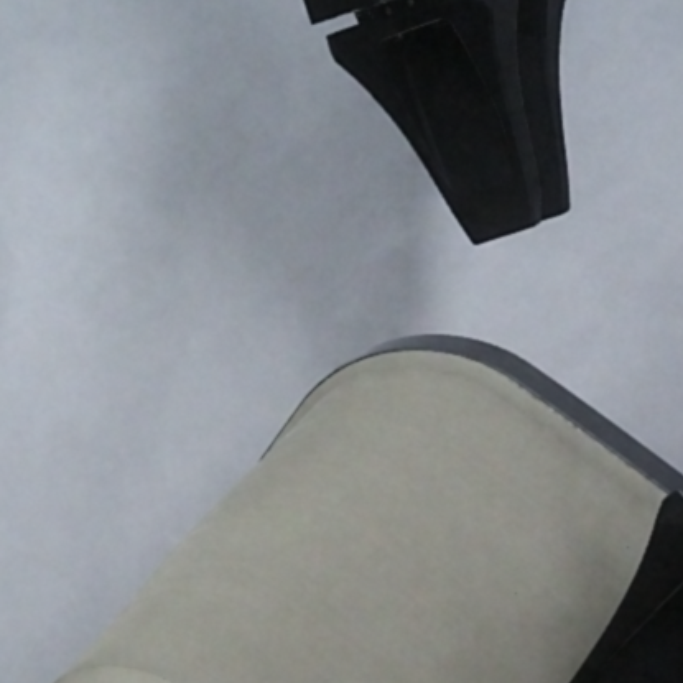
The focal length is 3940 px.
Tell me which of point (476, 649) and point (573, 15) sits nearer to the lens. Answer in a sentence.

When point (476, 649) and point (573, 15) are compared by distance to the camera, the closer is point (476, 649).

From where this photo was taken, how far away is point (101, 313)? [m] Round it. Answer in a sentence.

In camera coordinates, point (101, 313) has a depth of 1.3 metres.

Taking depth into account, what's the distance between point (68, 566) and point (476, 649)? [m] Round it. Answer in a sentence.

Point (476, 649) lies at a distance from point (68, 566) of about 0.3 metres.

Find the distance between point (137, 150) and point (278, 423). [m] Round it. Answer in a sentence.

Between point (137, 150) and point (278, 423), the distance is 0.1 metres.

How far is point (573, 15) away from point (357, 550)? [m] Round it. Answer in a sentence.

The estimated distance from point (357, 550) to point (573, 15) is 0.3 metres.

is point (137, 150) closer than 0.84 metres to the camera
Write 1 for yes and 0 for no.

0

In this picture, how far from the camera is point (278, 423)? [m] Round it. Answer in a sentence.

The distance between the lens and point (278, 423) is 1.3 metres.

What's the z-distance of point (68, 566) from the camera? [m] Round it. Answer in a sentence.

The estimated depth of point (68, 566) from the camera is 1.3 metres.

